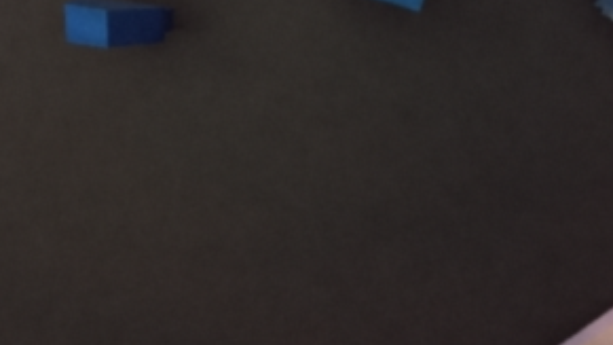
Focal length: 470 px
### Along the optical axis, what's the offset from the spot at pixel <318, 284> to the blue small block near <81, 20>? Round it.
Approx. -5 centimetres

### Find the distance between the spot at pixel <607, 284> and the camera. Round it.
Approx. 15 centimetres

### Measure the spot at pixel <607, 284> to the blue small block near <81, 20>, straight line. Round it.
Approx. 18 centimetres

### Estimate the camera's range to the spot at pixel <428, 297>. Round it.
Approx. 17 centimetres

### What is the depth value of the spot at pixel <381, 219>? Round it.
Approx. 16 centimetres

